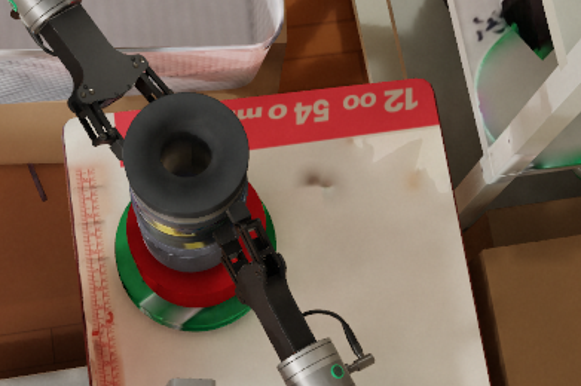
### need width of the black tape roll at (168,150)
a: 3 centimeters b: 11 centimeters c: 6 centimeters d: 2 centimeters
b

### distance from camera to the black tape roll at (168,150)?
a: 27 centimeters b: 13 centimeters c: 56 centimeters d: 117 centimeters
d

